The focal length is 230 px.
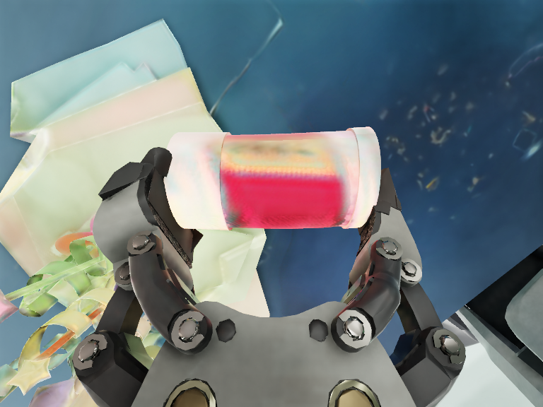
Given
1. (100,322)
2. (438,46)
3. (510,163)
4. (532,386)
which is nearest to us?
(100,322)

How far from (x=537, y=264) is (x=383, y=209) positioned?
0.66 meters

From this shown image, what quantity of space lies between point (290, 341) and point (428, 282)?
0.22 meters

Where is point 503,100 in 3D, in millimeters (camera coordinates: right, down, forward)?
(186, -83, 182)

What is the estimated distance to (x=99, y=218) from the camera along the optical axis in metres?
0.07

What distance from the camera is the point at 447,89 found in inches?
7.09

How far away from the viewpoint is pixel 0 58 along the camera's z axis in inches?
7.00

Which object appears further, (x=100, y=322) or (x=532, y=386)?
(x=532, y=386)

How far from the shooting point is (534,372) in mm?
253

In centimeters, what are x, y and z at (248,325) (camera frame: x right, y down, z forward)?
(-0.7, 3.5, 6.4)

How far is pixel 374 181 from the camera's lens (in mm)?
98

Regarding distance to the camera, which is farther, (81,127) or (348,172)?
(81,127)

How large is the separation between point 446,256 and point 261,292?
17.9 cm

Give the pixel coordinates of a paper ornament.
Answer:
[78, 247]

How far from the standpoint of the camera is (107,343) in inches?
2.68

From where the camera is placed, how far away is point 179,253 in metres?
0.10

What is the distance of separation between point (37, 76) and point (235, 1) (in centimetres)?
16.6

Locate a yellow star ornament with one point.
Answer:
(39, 372)

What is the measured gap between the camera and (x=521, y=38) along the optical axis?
0.17 metres
